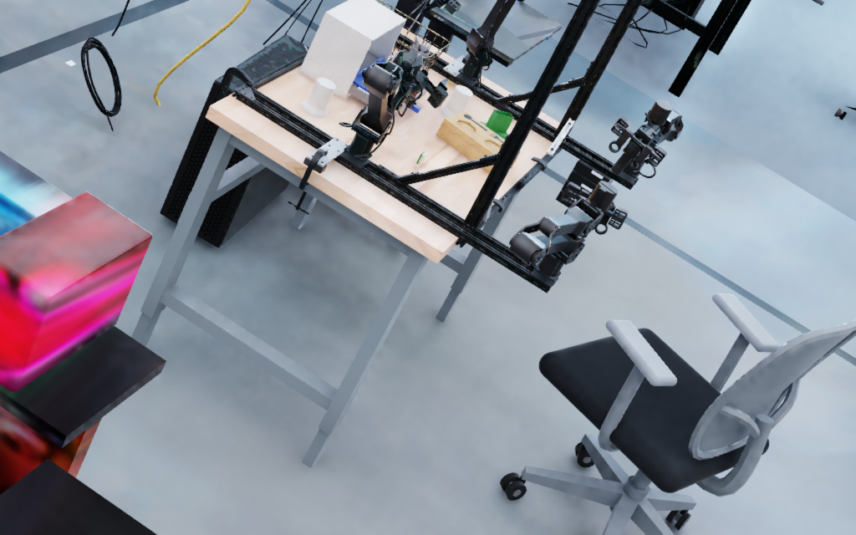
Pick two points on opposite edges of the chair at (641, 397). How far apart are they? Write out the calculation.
Real span ≈ 69.1 cm
Opposite edges: (539, 364), (769, 439)
Span in pixels = √((769 − 539)² + (439 − 364)²) = 242 px
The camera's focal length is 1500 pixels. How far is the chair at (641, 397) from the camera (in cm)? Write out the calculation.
Depth = focal length × real span / span in pixels = 1500 × 69.1 / 242 = 428.3 cm
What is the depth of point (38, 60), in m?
5.57
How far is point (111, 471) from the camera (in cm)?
397.4
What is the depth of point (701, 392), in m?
4.63
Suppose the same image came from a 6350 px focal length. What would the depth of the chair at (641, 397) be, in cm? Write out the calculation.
Depth = focal length × real span / span in pixels = 6350 × 69.1 / 242 = 1813.2 cm
